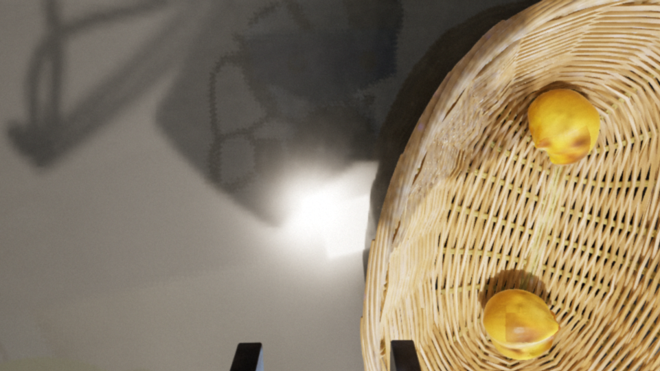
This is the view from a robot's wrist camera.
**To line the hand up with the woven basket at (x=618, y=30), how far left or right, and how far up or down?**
11.1 cm right and 9.6 cm up, then it's aligned.

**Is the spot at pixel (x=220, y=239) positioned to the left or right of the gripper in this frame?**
Left, that's it.

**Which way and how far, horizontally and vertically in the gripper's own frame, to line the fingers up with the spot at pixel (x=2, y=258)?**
Aligning the claw with the spot at pixel (x=2, y=258) in the tool frame takes 16.4 cm left and 1.2 cm down.

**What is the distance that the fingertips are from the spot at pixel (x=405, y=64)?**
15.2 cm, roughly.

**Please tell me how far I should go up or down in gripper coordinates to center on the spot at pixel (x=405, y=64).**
The up/down offset of the spot at pixel (x=405, y=64) from the tool axis, in the gripper's frame, is 8.2 cm up.

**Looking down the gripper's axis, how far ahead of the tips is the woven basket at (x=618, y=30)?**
8.3 cm from the fingertips.

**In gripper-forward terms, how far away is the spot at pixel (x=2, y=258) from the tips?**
About 12.4 cm along the axis.

